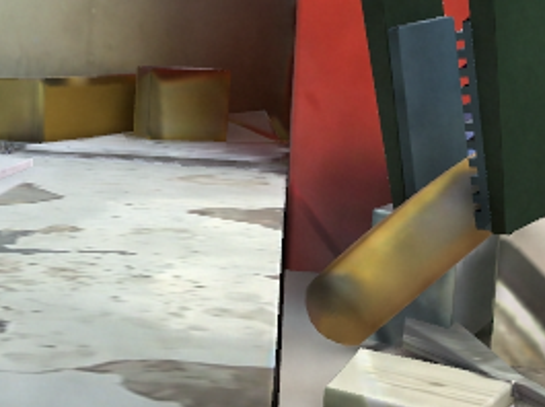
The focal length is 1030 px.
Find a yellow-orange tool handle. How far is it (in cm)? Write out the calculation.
Pixel: (408, 233)
Edge pixels: (378, 222), (431, 285)
Span in the image = sqrt((431 - 378)^2 + (285 - 222)^2) = 82 px
True span ≈ 1.7 cm
Depth = focal length * true span / span in the image = 1030 * 1.7 / 82 = 21.4 cm
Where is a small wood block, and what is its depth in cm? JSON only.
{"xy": [358, 387], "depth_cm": 44.3}
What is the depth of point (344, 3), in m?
0.721
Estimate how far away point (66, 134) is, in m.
0.853
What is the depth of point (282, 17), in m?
1.063
